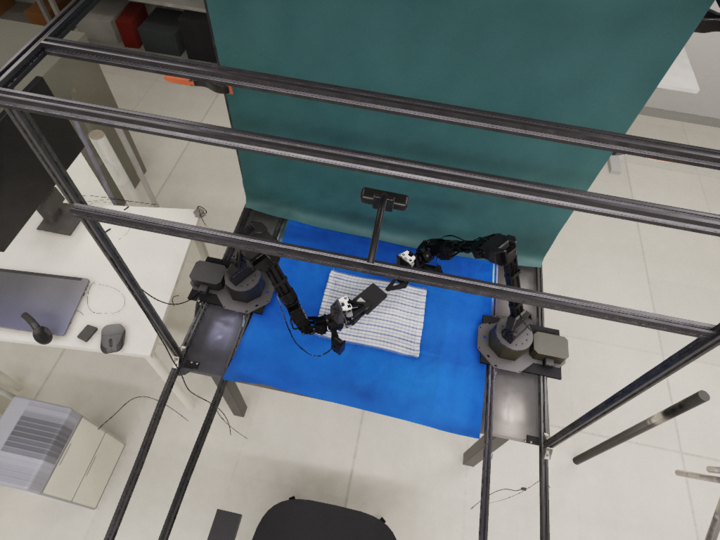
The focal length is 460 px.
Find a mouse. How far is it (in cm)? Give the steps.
Position in the image: (116, 344)
Endpoints: (113, 324), (113, 352)
Apparent size = 352 - 324 = 28 px
Actual size ~ 9.7 cm
Depth = focal length * actual size / apparent size = 460 * 9.7 / 28 = 159.4 cm
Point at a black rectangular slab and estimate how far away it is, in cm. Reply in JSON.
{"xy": [372, 293], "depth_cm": 150.0}
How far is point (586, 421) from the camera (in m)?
1.161
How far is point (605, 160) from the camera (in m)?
1.367
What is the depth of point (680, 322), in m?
0.787
